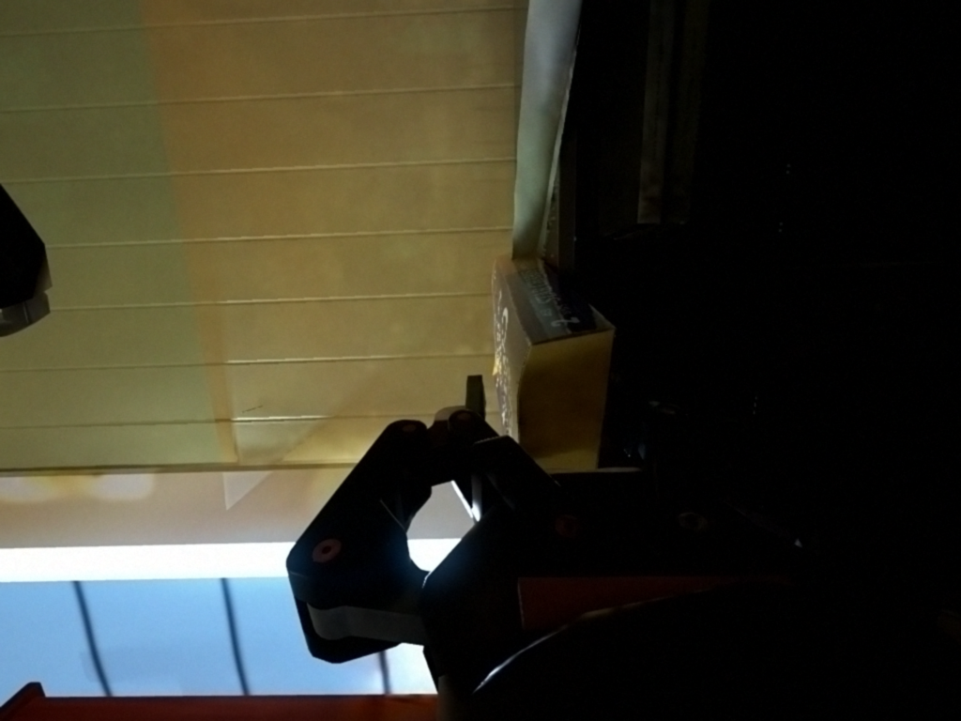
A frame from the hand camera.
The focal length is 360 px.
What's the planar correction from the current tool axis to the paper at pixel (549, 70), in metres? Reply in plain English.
0.001 m right and 0.135 m up should do it.
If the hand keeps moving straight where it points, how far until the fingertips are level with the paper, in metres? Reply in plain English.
0.026 m or so.
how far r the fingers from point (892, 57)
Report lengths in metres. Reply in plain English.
Roughly 0.311 m.
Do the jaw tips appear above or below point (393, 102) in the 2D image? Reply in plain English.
In the 2D image, the jaw tips are below point (393, 102).
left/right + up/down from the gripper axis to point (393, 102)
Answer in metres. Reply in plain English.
Aligning the claw with point (393, 102) in the end effector's frame takes 0.129 m left and 0.219 m up.
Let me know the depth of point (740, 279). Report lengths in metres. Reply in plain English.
About 0.220 m from the camera.
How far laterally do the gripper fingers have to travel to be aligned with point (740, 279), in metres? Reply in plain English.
It's 0.133 m right.
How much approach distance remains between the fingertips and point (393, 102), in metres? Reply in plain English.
About 0.369 m.
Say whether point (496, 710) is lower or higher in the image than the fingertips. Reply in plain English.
Point (496, 710) is lower in the image.
